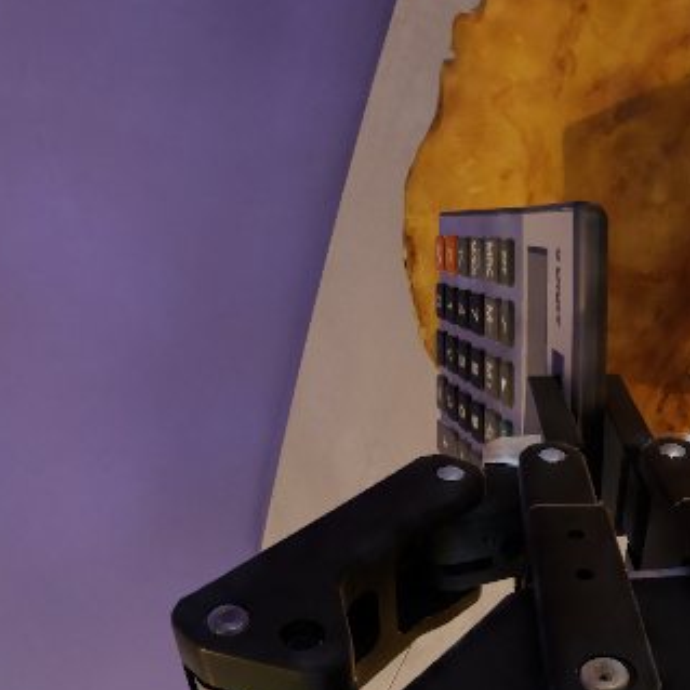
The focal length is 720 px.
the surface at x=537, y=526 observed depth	96 mm
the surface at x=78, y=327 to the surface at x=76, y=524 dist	202 mm
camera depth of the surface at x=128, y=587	673 mm
